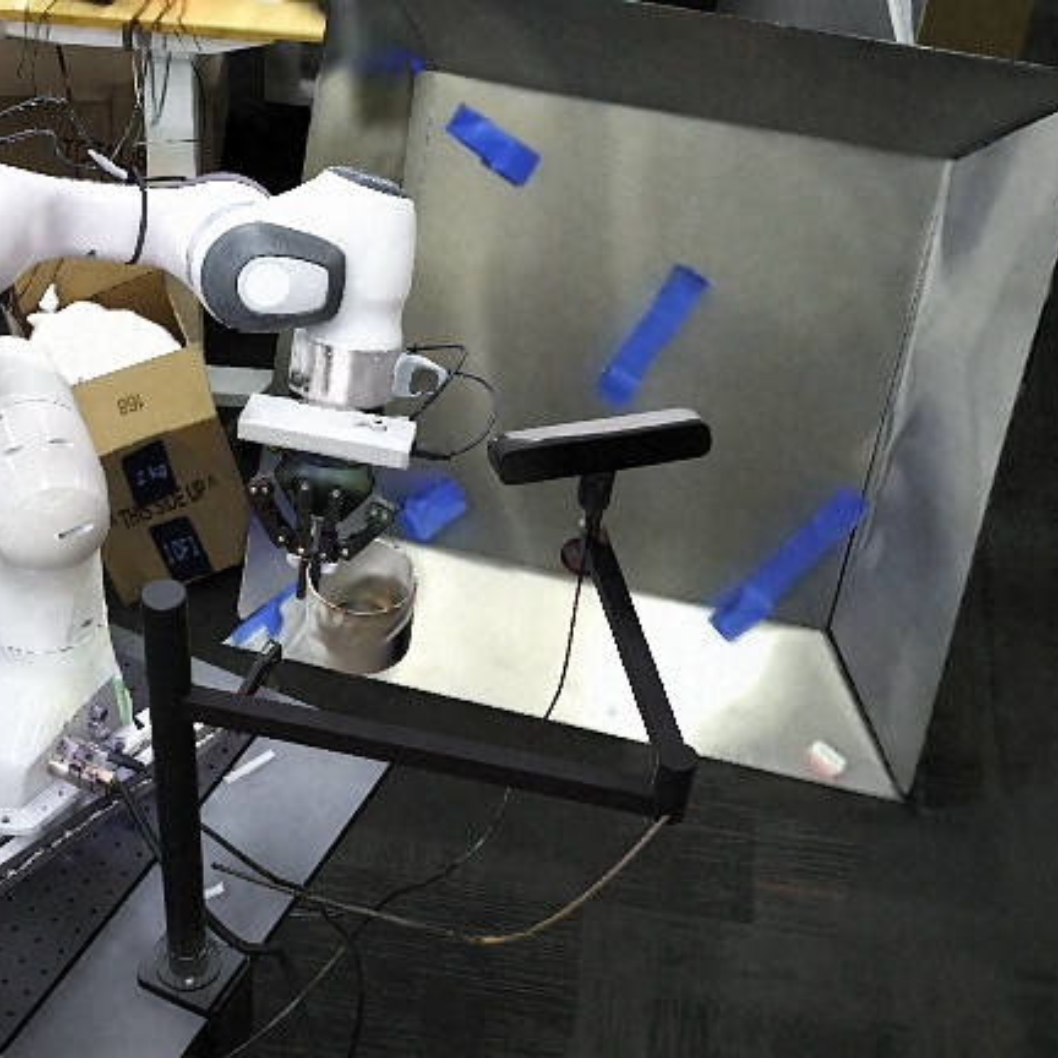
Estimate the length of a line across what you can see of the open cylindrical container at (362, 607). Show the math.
Actual size ≈ 8.9 cm
Edge pixels: (306, 607), (413, 607)
Apparent size = 413 − 306 = 107 px
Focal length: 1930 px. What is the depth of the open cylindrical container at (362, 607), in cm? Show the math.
Distance = focal length × actual size ÷ apparent size = 1930 × 8.9 ÷ 107 = 160.5 cm
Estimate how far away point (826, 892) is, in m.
2.80
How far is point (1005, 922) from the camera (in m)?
2.78
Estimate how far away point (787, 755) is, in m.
2.97
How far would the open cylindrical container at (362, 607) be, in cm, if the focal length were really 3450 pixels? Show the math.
Distance = focal length × actual size ÷ apparent size = 3450 × 8.9 ÷ 107 = 287.0 cm
